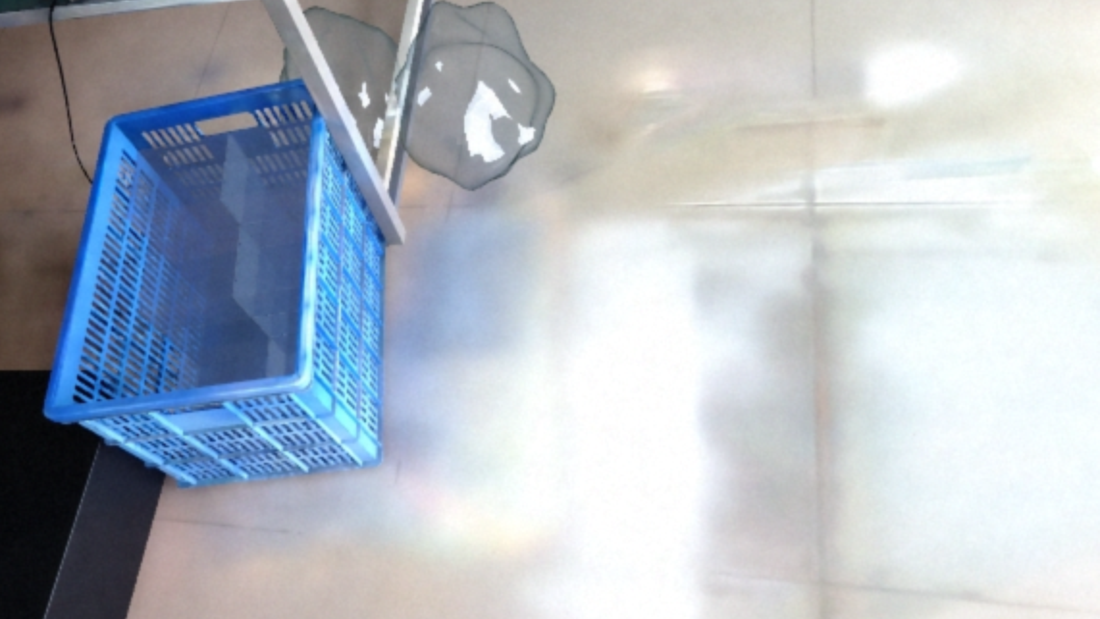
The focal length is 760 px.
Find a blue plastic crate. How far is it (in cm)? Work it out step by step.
Position in the image: (351, 429)
Endpoints: (213, 94), (213, 484)
Apparent size = 484 - 94 = 390 px
Physical size ≈ 77.6 cm
Distance = focal length × physical size / apparent size = 760 × 77.6 / 390 = 151.2 cm
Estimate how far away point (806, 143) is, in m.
1.643
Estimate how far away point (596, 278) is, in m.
1.613
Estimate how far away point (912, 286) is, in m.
1.465
